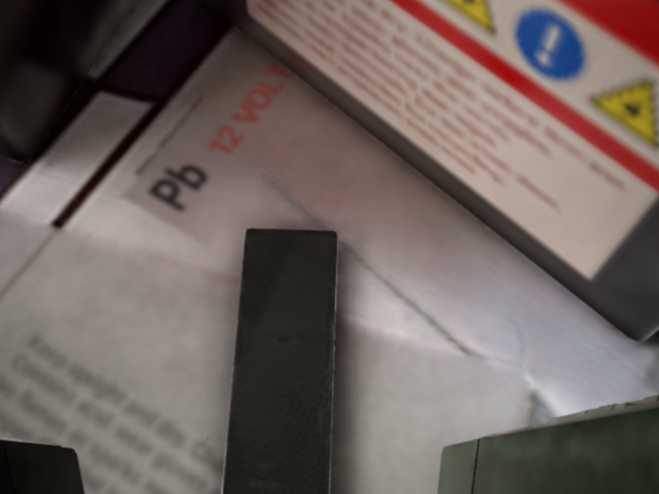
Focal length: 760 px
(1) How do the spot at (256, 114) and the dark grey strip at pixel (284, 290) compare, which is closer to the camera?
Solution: The dark grey strip at pixel (284, 290)
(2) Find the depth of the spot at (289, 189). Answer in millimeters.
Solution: 145mm
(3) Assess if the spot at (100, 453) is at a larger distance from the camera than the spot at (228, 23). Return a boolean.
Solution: False
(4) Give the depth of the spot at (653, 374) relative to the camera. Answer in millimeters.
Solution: 130mm
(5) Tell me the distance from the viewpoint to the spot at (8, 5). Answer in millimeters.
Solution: 126mm
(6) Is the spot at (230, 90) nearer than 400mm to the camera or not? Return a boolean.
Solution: True
